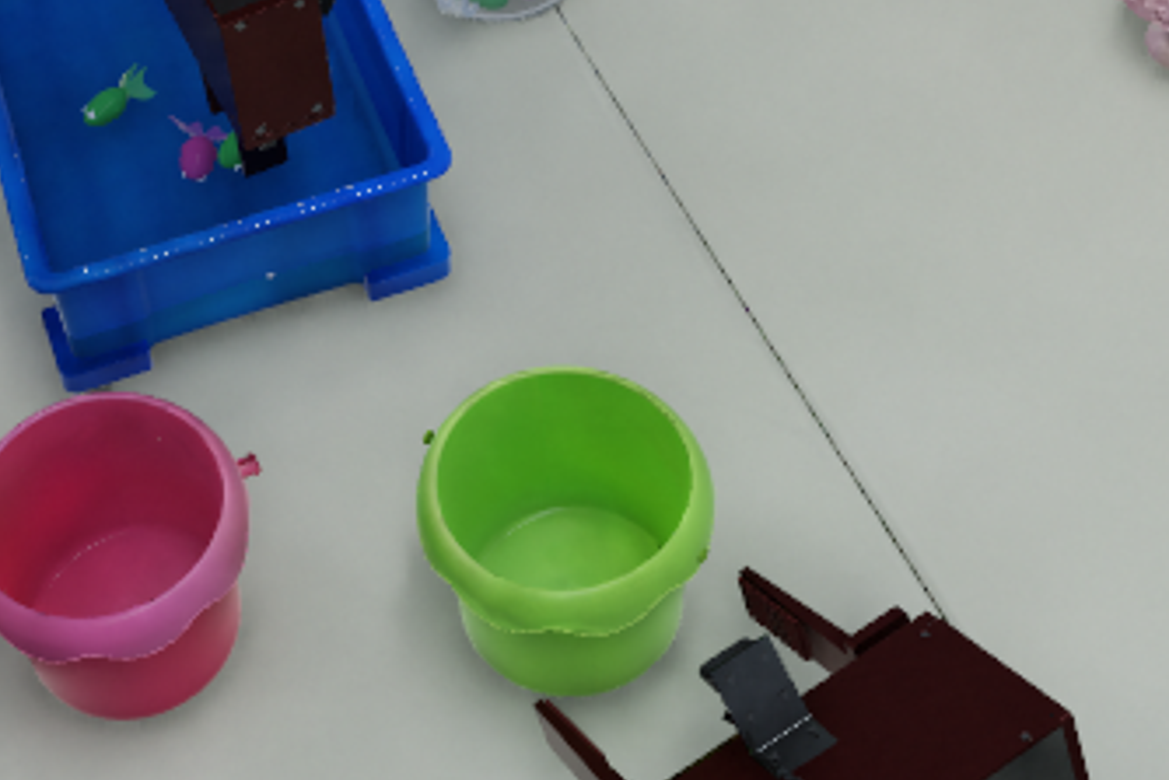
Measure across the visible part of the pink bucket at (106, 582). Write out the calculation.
True size: about 13.1 cm
Edge pixels: (66, 703), (140, 395)
Apparent size = sqrt((140 - 66)^2 + (703 - 395)^2) = 317 px
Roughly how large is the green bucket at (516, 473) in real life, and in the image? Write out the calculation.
True size: about 13.5 cm
Edge pixels: (497, 378), (651, 664)
Apparent size = sqrt((651 - 497)^2 + (664 - 378)^2) = 325 px
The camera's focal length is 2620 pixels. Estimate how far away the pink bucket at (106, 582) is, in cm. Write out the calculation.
Depth = focal length * true size / apparent size = 2620 * 13.1 / 317 = 108.3 cm
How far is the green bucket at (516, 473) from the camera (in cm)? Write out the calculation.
Depth = focal length * true size / apparent size = 2620 * 13.5 / 325 = 108.8 cm
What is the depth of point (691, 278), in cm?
123.5
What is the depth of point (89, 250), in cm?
126.5
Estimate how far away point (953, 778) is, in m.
0.919
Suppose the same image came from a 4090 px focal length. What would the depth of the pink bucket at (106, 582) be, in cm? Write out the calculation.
Depth = focal length * true size / apparent size = 4090 * 13.1 / 317 = 169.0 cm
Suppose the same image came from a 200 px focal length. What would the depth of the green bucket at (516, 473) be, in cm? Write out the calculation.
Depth = focal length * true size / apparent size = 200 * 13.5 / 325 = 8.3 cm
